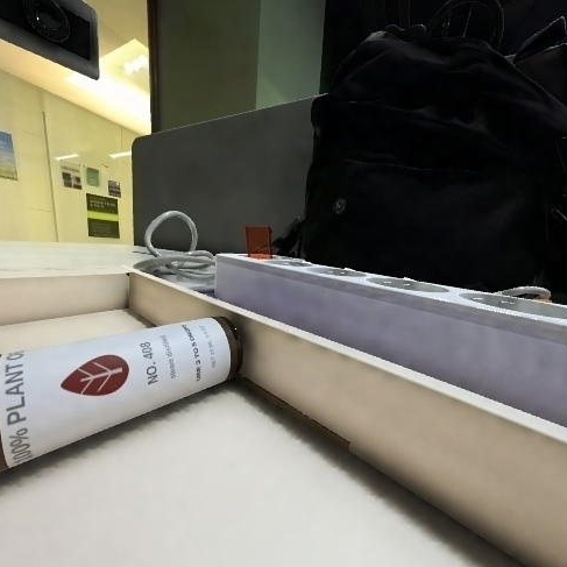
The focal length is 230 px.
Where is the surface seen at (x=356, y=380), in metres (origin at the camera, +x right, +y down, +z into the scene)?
(0.018, 0.025, 0.060)

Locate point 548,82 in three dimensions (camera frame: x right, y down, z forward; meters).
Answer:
(0.376, -0.287, 0.342)

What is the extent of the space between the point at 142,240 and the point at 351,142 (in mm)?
878

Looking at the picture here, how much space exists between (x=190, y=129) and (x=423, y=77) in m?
0.682

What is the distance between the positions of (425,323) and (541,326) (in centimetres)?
3.1

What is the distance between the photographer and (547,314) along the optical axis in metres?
0.098

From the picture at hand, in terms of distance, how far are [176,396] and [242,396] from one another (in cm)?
2.2

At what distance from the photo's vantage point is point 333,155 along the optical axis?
0.367m

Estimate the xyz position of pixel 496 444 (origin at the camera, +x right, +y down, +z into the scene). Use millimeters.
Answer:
(39, 30, 43)

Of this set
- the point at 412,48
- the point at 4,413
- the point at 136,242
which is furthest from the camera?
the point at 136,242

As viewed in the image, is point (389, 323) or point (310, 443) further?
point (389, 323)

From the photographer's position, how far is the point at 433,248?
0.919 ft

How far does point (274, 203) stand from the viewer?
2.097 feet

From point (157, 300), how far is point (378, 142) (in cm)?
34.6

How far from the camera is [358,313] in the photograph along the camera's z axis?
11.2 centimetres

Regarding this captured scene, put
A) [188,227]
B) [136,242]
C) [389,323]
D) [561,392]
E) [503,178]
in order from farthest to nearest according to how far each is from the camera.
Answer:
[136,242] > [188,227] > [503,178] > [389,323] > [561,392]

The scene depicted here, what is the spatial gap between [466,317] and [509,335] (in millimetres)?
12

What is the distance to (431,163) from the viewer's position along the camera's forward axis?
308 mm

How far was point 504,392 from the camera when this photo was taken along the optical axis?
77 mm

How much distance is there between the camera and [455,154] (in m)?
0.292

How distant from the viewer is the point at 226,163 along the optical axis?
698 mm

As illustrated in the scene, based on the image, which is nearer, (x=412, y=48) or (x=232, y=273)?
(x=232, y=273)

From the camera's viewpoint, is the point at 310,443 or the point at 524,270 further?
the point at 524,270
